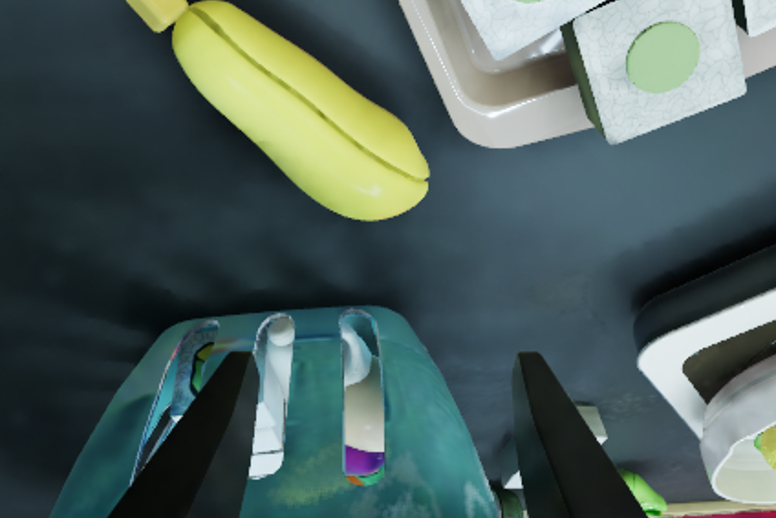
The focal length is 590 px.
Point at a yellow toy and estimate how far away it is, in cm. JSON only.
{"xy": [293, 127], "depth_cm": 15.6}
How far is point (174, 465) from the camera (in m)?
0.088
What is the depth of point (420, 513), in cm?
17.4
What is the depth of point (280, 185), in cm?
20.9
